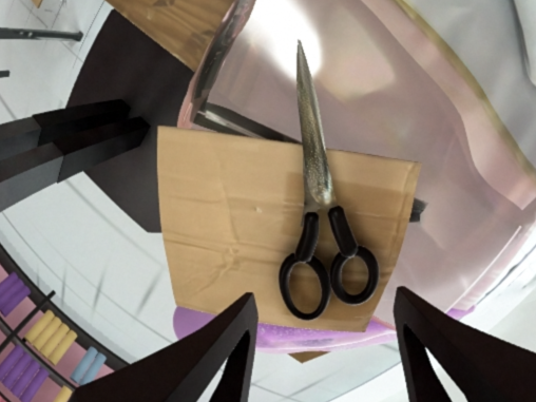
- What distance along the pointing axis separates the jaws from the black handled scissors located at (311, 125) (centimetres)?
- Roughly 7.7 centimetres ahead of the tips.
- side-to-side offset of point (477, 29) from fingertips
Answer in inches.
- Just about 3.8 inches to the right.
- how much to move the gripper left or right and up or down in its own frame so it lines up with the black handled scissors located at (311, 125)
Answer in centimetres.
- Move 0.7 centimetres to the left and 5.7 centimetres up.
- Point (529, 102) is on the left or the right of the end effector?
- For point (529, 102), it's right.
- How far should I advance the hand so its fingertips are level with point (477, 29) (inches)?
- About 3.0 inches.
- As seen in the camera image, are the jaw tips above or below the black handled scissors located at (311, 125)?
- The jaw tips appear below the black handled scissors located at (311, 125) in the camera image.
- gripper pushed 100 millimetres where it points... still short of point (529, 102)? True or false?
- false
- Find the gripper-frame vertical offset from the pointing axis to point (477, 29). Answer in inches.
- The gripper's vertical error to point (477, 29), expressed in its own frame, is 4.8 inches up.
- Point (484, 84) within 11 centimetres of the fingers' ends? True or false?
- false
